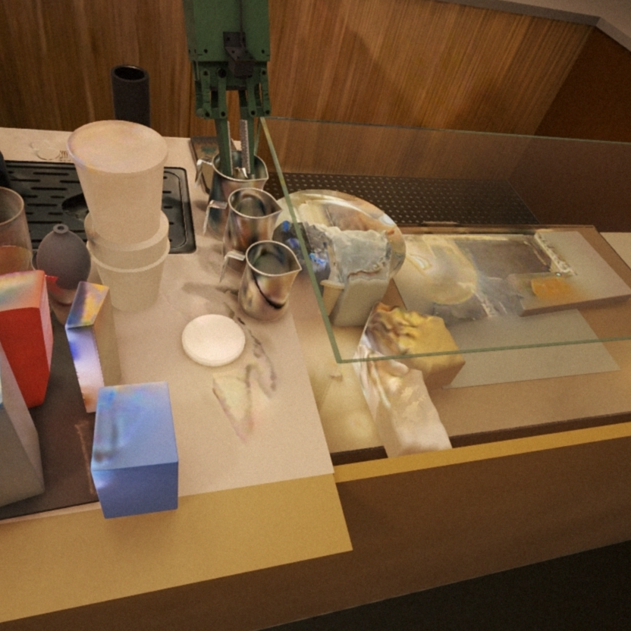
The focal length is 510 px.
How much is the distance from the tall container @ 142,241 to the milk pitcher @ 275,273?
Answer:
17.9 cm
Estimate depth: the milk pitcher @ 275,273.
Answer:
64.9 cm
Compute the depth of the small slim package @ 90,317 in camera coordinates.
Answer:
41.8 cm
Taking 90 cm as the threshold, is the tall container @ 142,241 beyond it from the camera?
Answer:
no
